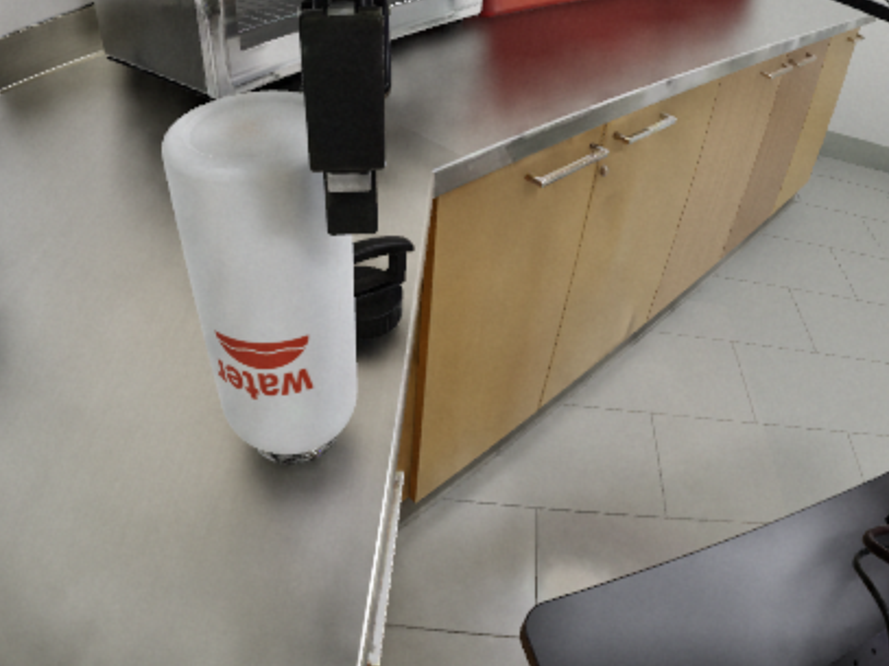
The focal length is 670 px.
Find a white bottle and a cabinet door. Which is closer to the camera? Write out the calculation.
White bottle: pixel (278, 317), depth ≈ 33.3 cm
Cabinet door: pixel (743, 129), depth ≈ 137.5 cm
Depths: 33.3 < 137.5
Answer: white bottle
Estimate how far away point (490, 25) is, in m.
1.077
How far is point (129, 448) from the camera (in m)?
0.459
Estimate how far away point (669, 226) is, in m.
1.369
